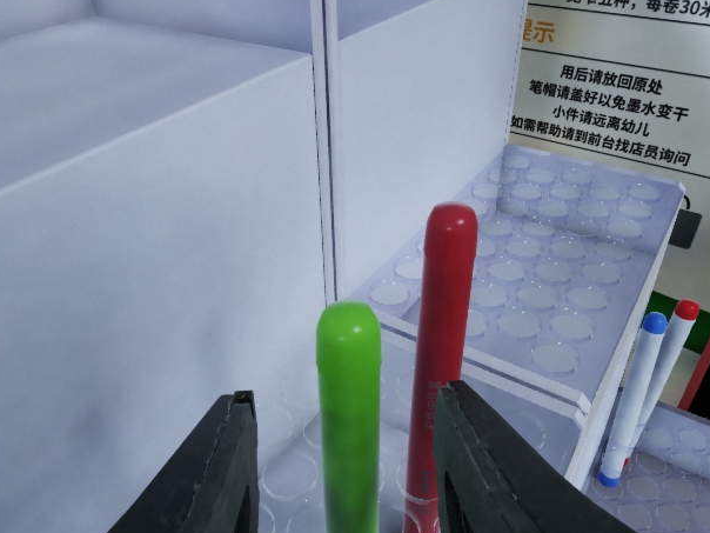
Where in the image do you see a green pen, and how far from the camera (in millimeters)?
(353, 347), 82 millimeters

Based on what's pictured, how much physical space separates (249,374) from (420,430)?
2.11 inches

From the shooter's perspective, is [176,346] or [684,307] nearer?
[176,346]

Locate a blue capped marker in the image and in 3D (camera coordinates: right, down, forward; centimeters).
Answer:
(629, 400), at (13.1, 6.4, 29.4)

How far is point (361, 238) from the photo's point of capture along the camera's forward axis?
0.199m

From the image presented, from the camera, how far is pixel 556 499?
0.208 ft

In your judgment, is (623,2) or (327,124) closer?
(327,124)

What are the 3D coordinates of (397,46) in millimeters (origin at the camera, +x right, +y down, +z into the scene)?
(13, -66, 181)

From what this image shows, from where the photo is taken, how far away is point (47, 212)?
3.88 inches

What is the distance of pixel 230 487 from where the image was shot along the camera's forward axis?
74 mm

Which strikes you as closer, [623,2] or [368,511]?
[368,511]

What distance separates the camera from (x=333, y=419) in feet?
0.298

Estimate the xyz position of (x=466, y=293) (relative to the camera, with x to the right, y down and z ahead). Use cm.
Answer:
(2.1, 0.5, 11.4)

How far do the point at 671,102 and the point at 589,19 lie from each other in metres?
0.063

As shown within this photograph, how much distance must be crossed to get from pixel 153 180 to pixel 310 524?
11.1 cm

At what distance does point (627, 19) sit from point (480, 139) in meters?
0.127

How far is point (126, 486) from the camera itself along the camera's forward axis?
136mm

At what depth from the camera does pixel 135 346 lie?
125 mm

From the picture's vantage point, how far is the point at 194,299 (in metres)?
0.137
